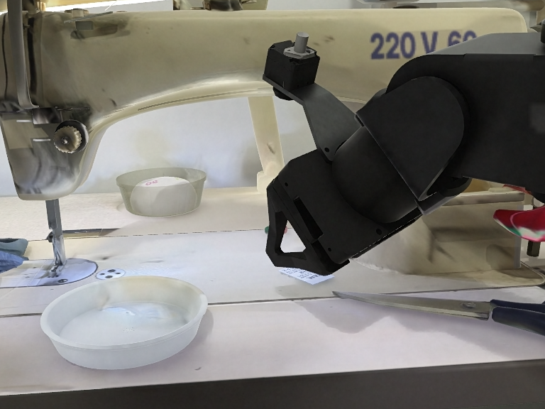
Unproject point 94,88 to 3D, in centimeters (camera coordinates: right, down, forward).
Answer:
(-13.6, -8.9, 42.0)

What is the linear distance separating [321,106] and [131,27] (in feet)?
0.563

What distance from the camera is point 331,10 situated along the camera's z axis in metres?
0.446

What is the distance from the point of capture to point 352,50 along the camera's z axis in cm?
43.4

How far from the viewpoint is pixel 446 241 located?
18.73 inches

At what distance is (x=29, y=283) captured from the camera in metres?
0.461

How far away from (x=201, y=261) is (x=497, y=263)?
0.846 ft

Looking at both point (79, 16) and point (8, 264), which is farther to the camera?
point (8, 264)

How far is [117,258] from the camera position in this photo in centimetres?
52.0

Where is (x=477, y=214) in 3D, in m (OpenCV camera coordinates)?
(0.170, 0.009, 0.474)

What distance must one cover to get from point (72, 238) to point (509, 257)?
1.386 ft

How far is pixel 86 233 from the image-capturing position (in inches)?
23.28

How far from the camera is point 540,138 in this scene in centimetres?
23.3

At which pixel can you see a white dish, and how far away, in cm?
(111, 334), 37.2 cm

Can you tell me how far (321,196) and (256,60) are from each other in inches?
6.11

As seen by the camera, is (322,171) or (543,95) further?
(322,171)

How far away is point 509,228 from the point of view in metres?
0.431

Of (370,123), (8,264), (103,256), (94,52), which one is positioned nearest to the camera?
(370,123)
